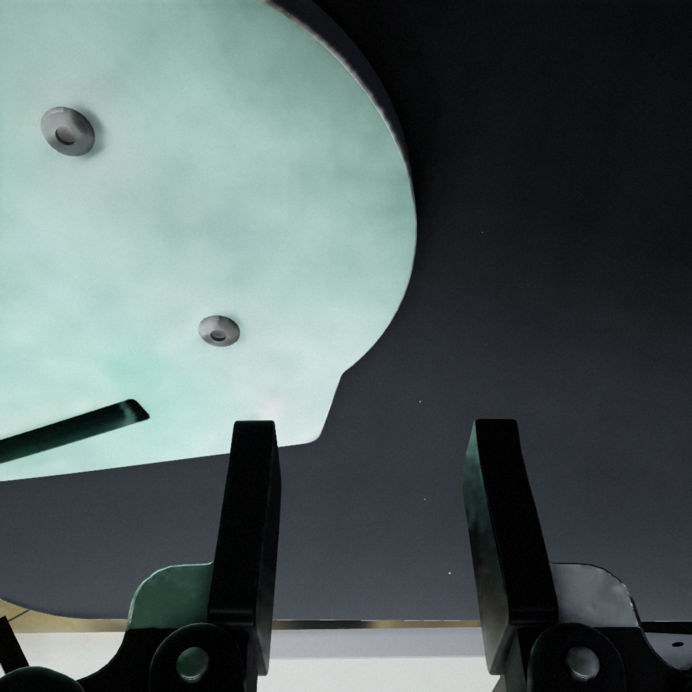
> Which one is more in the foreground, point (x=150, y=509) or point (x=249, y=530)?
point (x=249, y=530)
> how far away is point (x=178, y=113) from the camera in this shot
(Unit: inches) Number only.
6.5
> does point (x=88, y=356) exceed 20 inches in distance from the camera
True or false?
False
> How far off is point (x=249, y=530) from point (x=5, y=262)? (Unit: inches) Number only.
5.1
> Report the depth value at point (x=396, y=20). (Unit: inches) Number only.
6.7
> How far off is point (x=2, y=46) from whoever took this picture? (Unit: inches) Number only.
6.1
